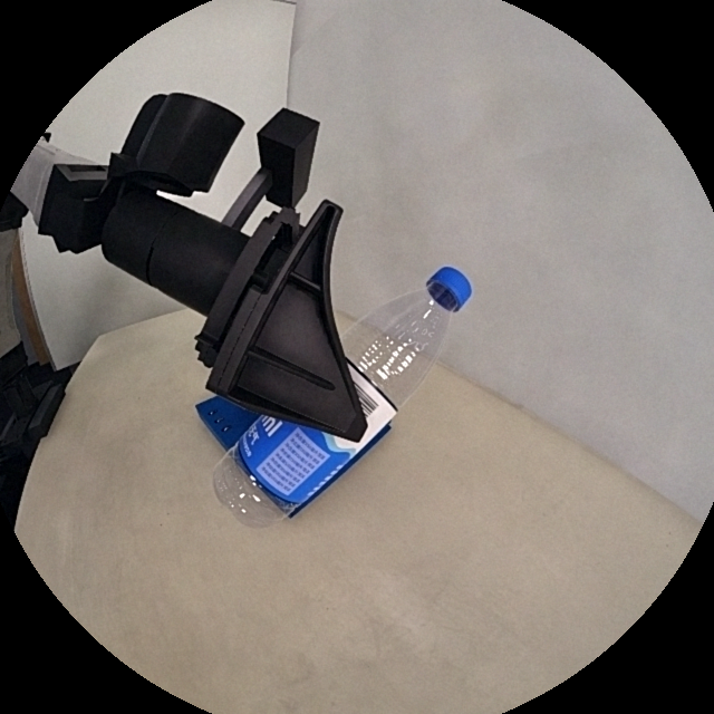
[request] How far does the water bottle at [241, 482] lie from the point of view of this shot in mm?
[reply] 137 millimetres
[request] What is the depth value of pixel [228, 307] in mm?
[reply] 116 millimetres
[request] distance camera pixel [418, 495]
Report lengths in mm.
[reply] 214 millimetres
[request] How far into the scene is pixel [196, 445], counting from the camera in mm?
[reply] 255 millimetres
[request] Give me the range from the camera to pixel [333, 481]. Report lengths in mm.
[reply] 228 millimetres
